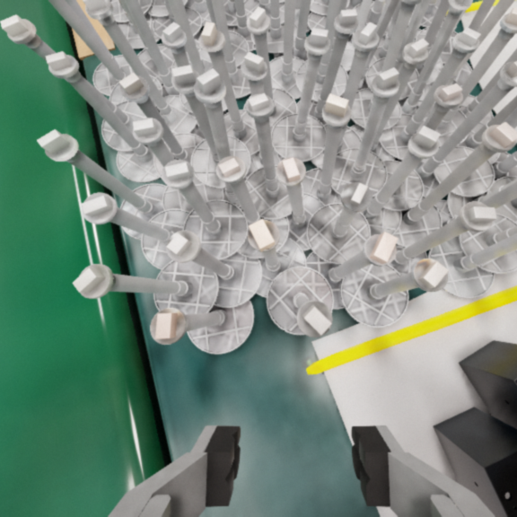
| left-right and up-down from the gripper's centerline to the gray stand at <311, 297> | Right by 3.1 centimetres, up by 4.6 centimetres. |
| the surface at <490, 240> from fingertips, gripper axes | Right by 29.4 centimetres, up by 13.0 centimetres, forward by 21.0 centimetres. |
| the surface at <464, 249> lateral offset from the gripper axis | Right by 26.2 centimetres. |
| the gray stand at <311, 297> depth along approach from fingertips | 21.1 centimetres. |
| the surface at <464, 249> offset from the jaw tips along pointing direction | 21.9 centimetres. |
